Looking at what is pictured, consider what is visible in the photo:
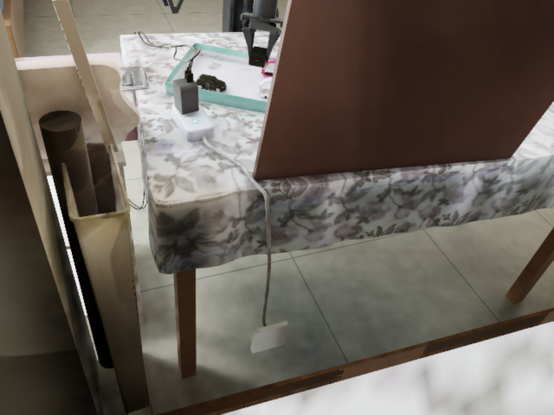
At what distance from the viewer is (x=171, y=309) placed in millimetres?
1560

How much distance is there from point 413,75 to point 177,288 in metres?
0.69

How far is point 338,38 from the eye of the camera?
712 millimetres

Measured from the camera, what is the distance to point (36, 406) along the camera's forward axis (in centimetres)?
100.0

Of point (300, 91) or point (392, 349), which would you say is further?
point (392, 349)

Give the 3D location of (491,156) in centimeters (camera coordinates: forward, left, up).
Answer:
(106.7, -48.3, 11.6)

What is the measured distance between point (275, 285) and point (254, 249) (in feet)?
2.22

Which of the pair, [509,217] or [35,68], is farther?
[509,217]

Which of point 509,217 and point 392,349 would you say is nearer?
point 392,349

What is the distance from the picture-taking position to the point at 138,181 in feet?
6.60

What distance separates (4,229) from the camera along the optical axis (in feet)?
2.22

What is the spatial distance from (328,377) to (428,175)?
71.8cm

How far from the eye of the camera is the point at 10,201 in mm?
650

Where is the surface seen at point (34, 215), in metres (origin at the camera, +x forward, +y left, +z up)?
(0.681, 0.349, -0.012)

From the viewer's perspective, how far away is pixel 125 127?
1023mm

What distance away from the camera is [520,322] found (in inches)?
64.55

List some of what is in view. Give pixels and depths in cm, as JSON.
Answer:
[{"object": "white power strip", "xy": [191, 132], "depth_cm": 98.1}, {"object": "power cord", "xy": [268, 279], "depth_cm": 104.6}, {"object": "black plug charger", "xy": [256, 58], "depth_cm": 115.9}, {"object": "dark grey charger block", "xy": [187, 105], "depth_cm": 100.6}]

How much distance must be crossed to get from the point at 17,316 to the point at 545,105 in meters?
1.08
